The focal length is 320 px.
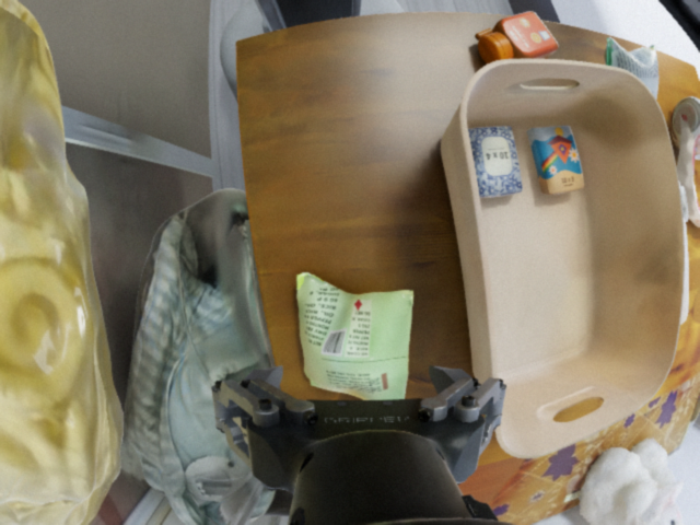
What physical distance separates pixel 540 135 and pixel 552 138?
14mm

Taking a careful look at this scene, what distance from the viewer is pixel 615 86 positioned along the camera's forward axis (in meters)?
0.176

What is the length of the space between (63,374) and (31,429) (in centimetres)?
5.1

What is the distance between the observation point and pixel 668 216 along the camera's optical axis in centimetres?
17.8

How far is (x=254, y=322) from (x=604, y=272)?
0.388 m

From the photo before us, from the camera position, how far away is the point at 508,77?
18.0cm

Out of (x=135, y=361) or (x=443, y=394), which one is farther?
(x=135, y=361)

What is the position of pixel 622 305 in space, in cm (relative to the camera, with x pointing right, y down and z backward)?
(29.2, 4.6, -25.1)

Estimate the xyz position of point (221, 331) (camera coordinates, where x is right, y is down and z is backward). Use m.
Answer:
(-0.191, 0.103, -0.441)

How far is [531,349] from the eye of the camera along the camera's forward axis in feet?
0.997

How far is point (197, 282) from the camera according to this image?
48.6cm

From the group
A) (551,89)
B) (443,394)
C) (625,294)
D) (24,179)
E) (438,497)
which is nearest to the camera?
(438,497)

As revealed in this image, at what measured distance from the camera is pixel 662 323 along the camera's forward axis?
0.197m

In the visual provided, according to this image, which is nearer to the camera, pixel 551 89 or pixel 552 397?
pixel 551 89

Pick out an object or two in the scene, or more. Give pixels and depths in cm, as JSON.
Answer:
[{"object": "light green snack bag", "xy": [366, 353], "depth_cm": 23.9}, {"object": "orange square bottle", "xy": [538, 45], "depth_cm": 22.7}, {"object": "beige storage basket", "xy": [584, 287], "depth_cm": 29.3}, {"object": "white plush lamb", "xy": [611, 493], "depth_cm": 26.9}, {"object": "colourful pocket tissue pack", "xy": [548, 143], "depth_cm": 25.1}]

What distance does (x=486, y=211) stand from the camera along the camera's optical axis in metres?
0.288

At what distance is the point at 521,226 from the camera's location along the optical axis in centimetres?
28.8

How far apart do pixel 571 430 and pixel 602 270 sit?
0.588ft
